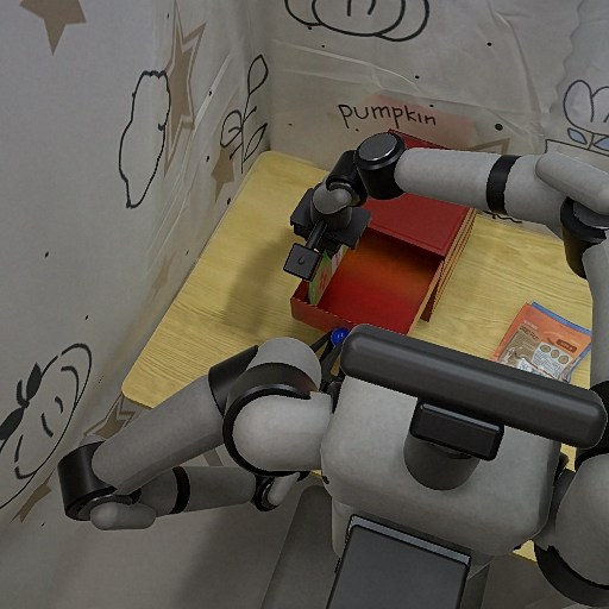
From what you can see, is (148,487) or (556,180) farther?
(148,487)

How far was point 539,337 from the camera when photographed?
1.227 m

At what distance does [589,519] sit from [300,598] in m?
1.206

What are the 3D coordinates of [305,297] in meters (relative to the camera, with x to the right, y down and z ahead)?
(0.001, -0.011, 1.127)

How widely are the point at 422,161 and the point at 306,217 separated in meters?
0.243

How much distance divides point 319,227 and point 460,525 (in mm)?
472

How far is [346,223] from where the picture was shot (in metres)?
0.954

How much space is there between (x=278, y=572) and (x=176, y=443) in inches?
38.05

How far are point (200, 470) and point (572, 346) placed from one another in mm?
698

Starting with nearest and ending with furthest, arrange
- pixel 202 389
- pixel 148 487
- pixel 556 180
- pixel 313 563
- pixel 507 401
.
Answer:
pixel 507 401
pixel 556 180
pixel 202 389
pixel 148 487
pixel 313 563

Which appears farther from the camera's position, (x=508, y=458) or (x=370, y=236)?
(x=370, y=236)

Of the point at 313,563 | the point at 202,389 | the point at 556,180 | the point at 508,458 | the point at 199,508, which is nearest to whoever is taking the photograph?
the point at 508,458

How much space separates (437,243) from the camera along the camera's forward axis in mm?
1093

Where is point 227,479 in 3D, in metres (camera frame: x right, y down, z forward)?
(-0.107, 0.244, 0.953)

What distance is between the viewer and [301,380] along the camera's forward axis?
0.656 meters

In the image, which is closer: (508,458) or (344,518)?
(508,458)

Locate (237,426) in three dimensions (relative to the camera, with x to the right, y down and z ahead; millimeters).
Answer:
(-61, 111, 625)

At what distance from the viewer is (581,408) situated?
1.440 ft

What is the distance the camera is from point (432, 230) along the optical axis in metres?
1.106

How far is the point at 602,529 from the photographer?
0.469 meters

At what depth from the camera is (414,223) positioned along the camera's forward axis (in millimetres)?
1114

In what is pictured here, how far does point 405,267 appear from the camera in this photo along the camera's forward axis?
115.2 cm

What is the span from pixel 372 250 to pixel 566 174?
548 millimetres
